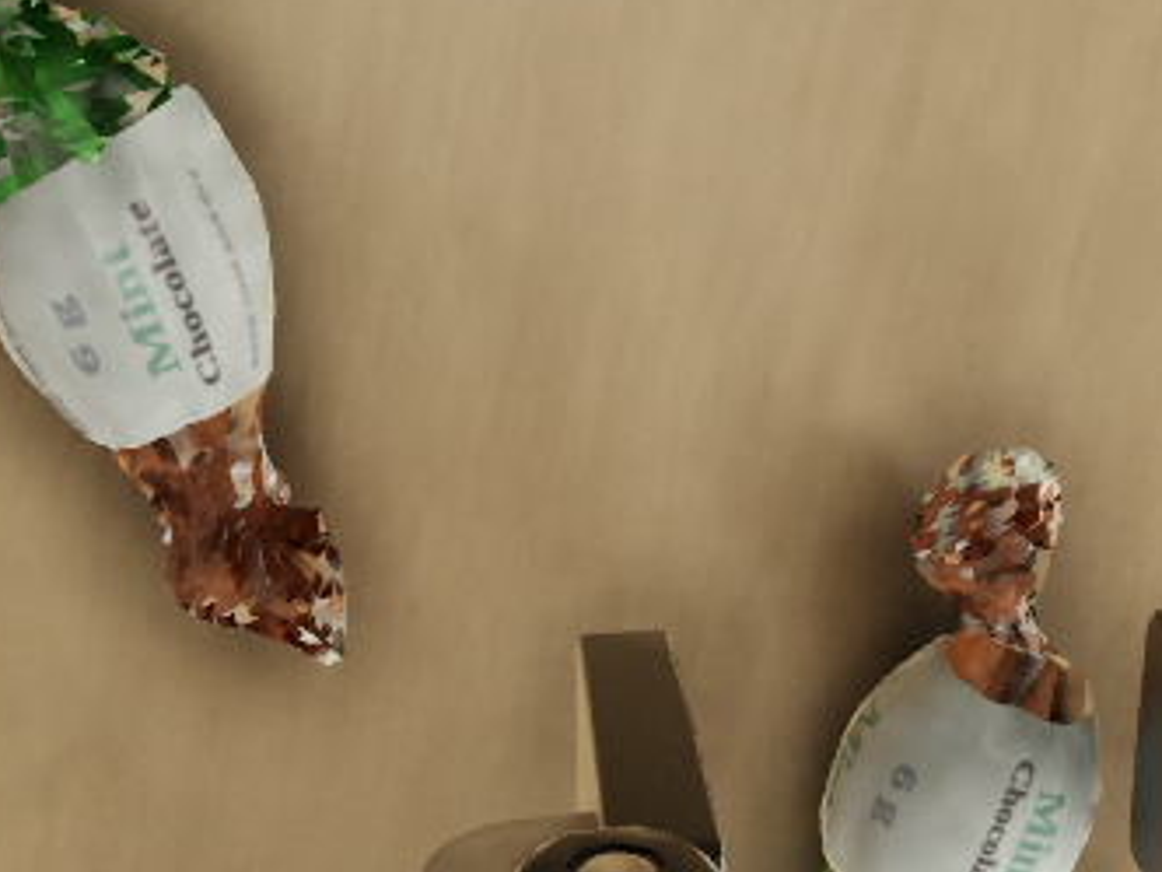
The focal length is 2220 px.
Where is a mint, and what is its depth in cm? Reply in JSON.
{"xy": [943, 803], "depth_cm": 17.4}
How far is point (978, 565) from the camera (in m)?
0.17
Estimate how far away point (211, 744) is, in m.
0.19
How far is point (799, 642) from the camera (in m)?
0.18
